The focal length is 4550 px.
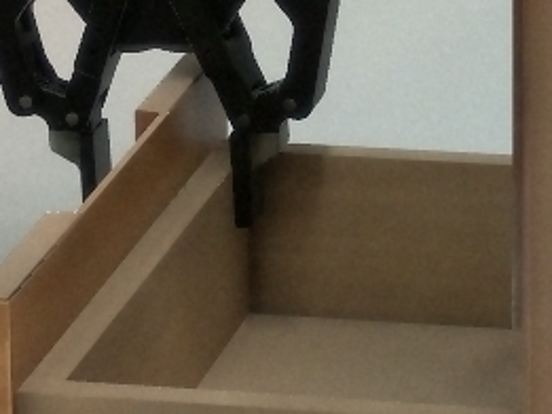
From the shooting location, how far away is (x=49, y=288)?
5.025ft

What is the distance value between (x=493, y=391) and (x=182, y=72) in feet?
0.566

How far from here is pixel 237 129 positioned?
1.721 metres

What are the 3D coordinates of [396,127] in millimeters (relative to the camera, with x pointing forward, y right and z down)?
(2230, 59, -39)

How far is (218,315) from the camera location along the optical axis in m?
1.721

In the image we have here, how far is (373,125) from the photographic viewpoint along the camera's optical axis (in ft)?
7.330

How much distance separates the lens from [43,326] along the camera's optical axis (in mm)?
1527

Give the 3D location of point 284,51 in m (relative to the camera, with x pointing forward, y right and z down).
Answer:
(2.362, 0.004, -0.081)

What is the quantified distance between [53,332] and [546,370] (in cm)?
19.5

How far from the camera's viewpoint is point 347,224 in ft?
5.742

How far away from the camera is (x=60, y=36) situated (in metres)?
2.396

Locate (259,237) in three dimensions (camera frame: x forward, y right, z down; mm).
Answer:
(1760, -7, 12)

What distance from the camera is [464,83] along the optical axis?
2.301 m

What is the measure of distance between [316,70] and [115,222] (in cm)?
13.2

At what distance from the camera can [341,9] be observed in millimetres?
2438
